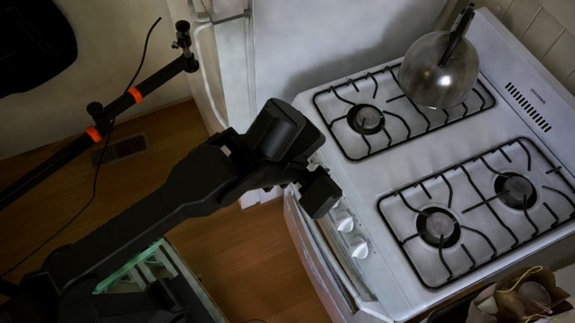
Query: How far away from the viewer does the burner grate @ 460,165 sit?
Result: approximately 96.7 centimetres
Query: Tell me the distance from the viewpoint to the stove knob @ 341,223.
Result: approximately 96.0 centimetres
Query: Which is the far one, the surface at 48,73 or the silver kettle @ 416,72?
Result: the surface at 48,73
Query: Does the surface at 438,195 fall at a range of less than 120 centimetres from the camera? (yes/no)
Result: yes
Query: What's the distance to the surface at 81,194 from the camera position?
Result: approximately 195.6 centimetres
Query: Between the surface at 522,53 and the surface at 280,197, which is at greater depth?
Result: the surface at 280,197
